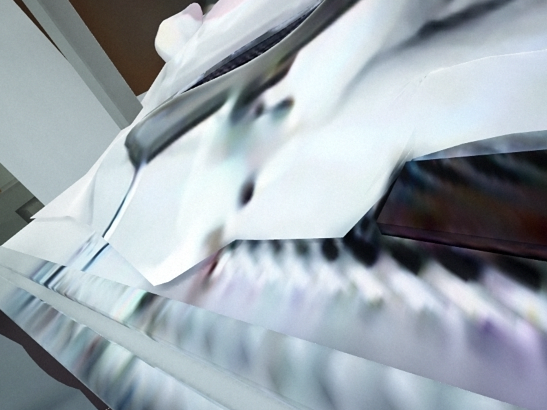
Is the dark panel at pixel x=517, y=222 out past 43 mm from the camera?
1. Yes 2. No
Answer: 1
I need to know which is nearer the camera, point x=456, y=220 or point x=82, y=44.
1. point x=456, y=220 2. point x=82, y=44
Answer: 1
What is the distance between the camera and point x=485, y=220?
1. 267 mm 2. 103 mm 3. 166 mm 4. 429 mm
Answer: 2
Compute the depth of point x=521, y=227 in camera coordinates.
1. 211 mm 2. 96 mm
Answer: 2
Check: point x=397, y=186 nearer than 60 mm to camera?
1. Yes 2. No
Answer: 2
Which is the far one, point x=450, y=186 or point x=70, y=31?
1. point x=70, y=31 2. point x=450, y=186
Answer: 1
